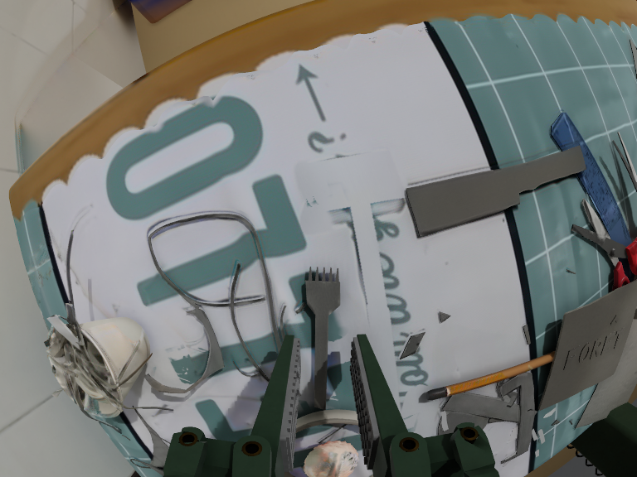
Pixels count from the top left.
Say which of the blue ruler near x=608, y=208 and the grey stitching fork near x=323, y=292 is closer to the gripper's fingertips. grey stitching fork
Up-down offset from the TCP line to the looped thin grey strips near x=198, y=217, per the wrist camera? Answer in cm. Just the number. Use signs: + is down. -6.9
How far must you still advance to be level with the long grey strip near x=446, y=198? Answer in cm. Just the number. 3.1
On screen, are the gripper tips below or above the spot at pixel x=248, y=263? Below.
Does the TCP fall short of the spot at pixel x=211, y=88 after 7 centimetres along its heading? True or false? False.
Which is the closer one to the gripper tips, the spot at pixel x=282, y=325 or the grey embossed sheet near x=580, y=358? spot at pixel x=282, y=325
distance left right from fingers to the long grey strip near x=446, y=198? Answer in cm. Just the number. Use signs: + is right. 7.1
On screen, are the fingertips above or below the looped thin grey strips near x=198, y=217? Below.
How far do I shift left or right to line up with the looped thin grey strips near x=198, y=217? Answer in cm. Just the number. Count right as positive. -7.2
